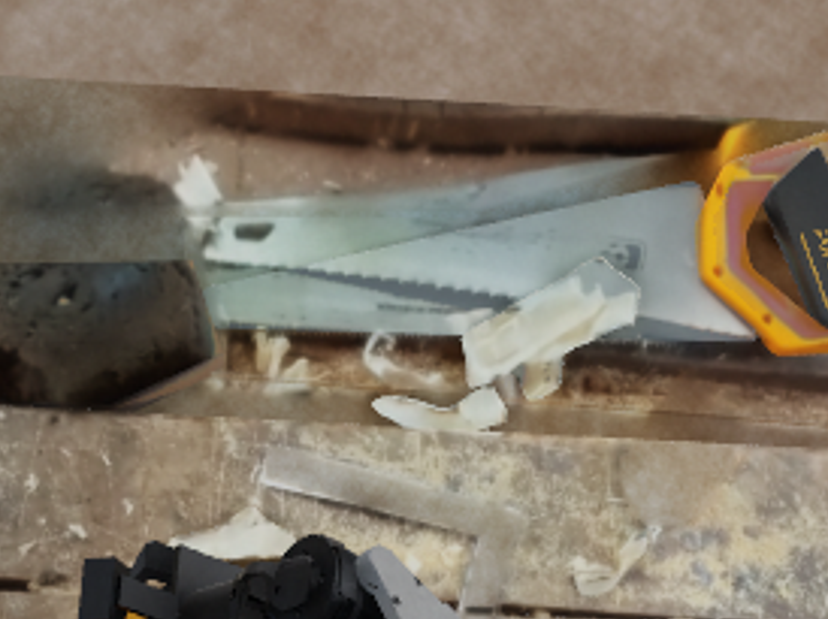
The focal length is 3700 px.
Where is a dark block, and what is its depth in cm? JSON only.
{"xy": [149, 351], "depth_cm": 266.9}
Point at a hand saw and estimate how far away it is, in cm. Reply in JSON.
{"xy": [657, 252], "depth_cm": 272.0}
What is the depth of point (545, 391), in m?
2.69
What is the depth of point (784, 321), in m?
2.70
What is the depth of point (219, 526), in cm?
264.5
